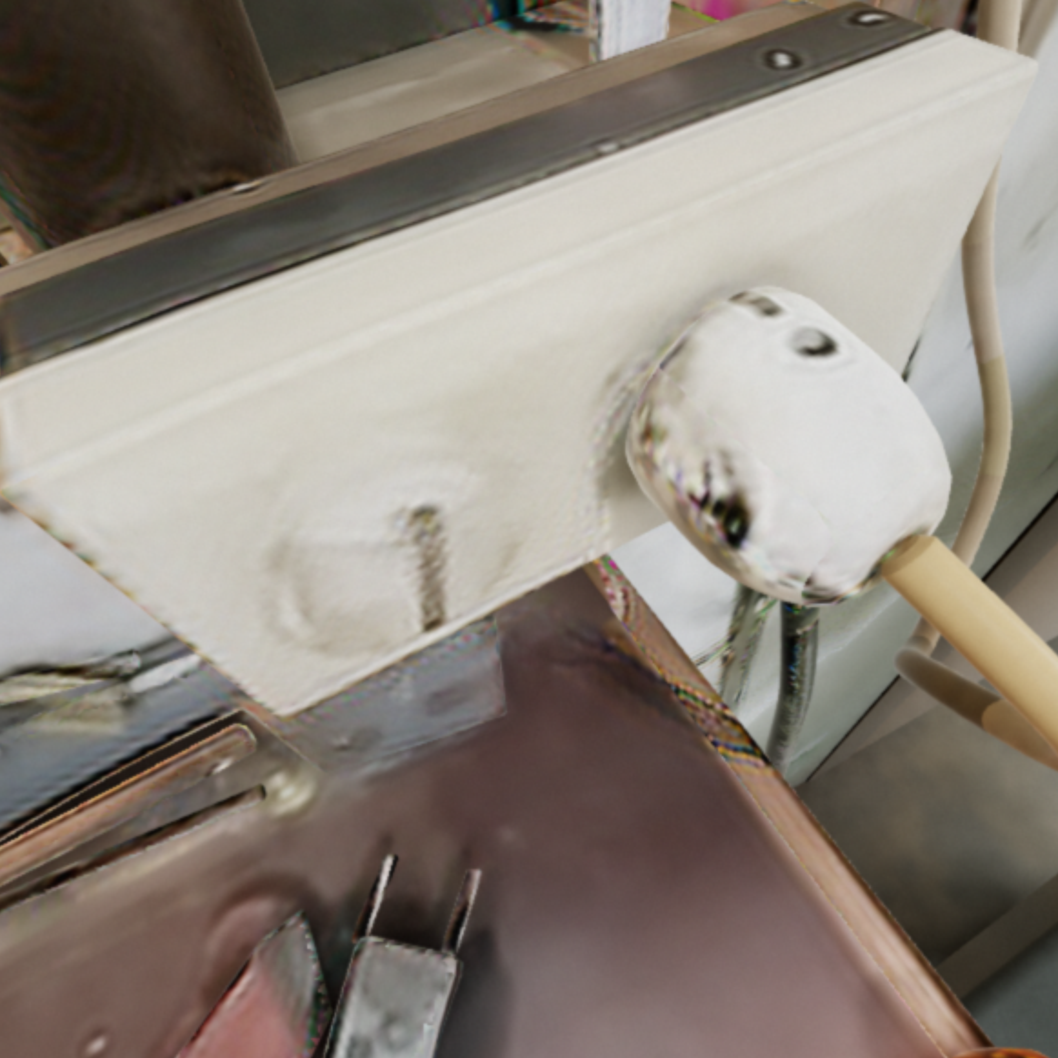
the white plug near (802, 522) measured width = 38mm
nearer item, the long brown bar near (231, 740) vs the red slotted bracket near (286, 986) = The red slotted bracket
camera-to-grey plug near (375, 1029) distance = 121mm
the cream power outlet box near (204, 384) depth estimate = 63mm
Euclidean the grey plug near (375, 1029)–the white plug near (802, 522) = 122mm
direct distance the long brown bar near (231, 740)–the cream power outlet box near (204, 384) = 126mm
